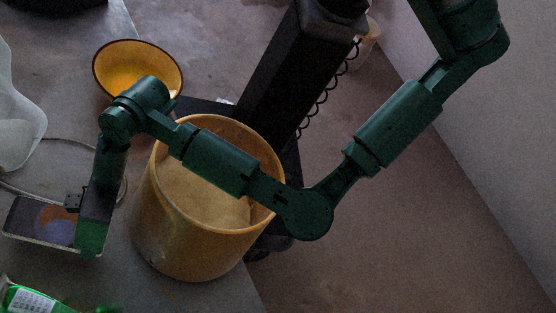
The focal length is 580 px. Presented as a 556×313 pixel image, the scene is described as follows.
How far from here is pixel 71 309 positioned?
0.941 meters

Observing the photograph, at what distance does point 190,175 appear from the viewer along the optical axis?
1152mm

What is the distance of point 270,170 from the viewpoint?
108.1 cm

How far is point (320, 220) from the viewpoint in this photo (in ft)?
2.480

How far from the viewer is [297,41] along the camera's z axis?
51.67 inches

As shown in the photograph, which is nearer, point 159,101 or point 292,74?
point 159,101

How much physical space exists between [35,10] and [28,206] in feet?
1.699

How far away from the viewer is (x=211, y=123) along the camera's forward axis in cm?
107.4

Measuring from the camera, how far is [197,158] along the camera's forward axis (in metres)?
0.755

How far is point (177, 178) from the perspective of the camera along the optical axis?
113.8cm

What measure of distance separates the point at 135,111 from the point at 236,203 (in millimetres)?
425

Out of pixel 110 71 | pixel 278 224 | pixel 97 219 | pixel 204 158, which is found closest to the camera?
pixel 204 158

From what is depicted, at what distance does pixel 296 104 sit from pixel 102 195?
2.374ft

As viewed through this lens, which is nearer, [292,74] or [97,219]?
[97,219]

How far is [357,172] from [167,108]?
27.7cm

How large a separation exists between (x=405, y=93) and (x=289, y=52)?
23.06 inches

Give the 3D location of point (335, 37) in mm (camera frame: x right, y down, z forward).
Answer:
(130, -268, 1317)

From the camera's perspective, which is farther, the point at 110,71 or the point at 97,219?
the point at 110,71

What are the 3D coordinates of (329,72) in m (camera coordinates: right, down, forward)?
(0.122, -0.201, 1.396)

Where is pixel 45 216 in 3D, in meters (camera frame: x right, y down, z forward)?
(-0.392, 0.102, 0.989)

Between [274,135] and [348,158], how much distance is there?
790 millimetres

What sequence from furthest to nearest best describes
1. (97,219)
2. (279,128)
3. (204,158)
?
(279,128), (97,219), (204,158)

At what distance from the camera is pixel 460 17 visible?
75.1cm
